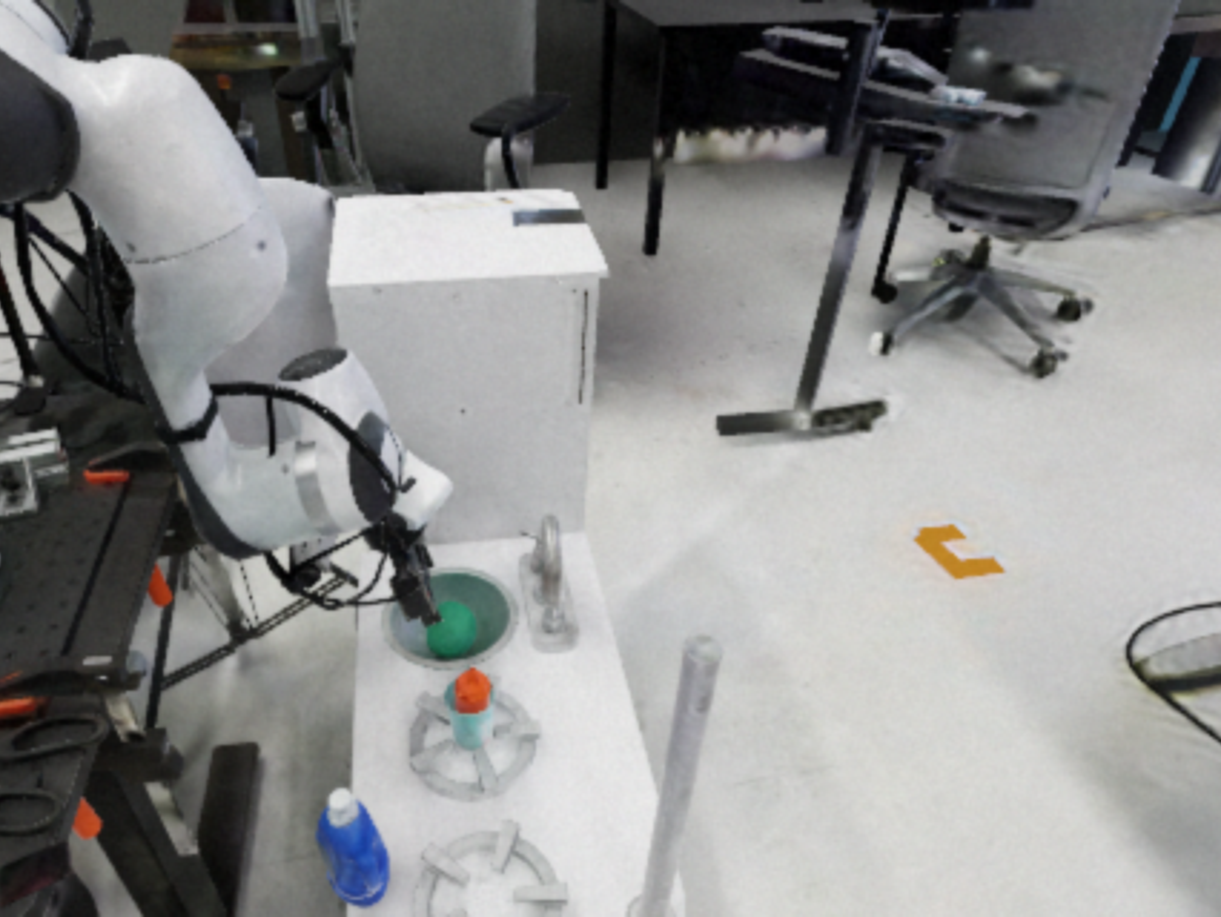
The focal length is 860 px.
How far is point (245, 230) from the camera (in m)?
0.589
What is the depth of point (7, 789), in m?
0.567
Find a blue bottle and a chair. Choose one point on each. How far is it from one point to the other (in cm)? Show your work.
Blue bottle: at (365, 884), depth ≈ 72.7 cm
Chair: at (878, 348), depth ≈ 242.7 cm
Difference across the image ≈ 130.1 cm
Depth difference = 242.7 - 72.7 = 170.0 cm
Total distance = √(difference across the image² + depth difference²) = √(130.1² + 170.0²) = 214.1 cm
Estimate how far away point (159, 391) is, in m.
0.668
